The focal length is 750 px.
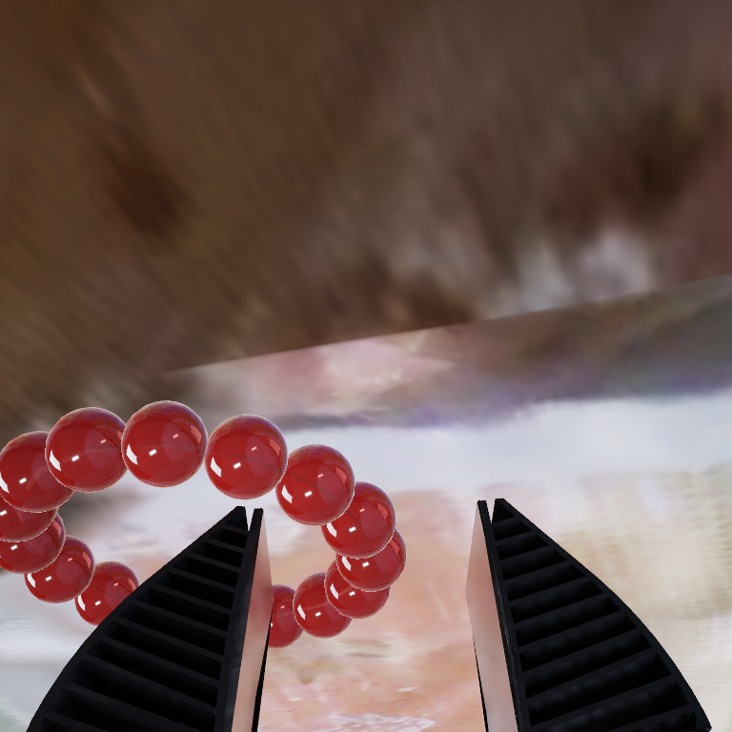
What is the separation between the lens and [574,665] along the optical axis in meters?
0.102

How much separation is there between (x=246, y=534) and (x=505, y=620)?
0.042 metres

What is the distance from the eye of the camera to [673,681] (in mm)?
98

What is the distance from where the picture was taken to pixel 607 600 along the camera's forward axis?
10.9 cm

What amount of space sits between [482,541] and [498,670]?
20mm

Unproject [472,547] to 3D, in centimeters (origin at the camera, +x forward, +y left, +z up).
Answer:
(13.1, -1.9, -3.2)

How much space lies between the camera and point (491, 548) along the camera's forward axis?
0.116 m

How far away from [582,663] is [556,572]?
1.4 centimetres

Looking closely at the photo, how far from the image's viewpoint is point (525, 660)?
0.340 feet

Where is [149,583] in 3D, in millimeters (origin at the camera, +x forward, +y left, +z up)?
(111, 32, -32)

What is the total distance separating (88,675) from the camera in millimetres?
104

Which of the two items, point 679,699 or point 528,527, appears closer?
point 679,699

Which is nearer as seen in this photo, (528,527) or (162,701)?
(162,701)

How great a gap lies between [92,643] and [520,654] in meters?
0.059

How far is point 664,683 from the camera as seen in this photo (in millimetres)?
98

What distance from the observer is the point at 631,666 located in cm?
10.1
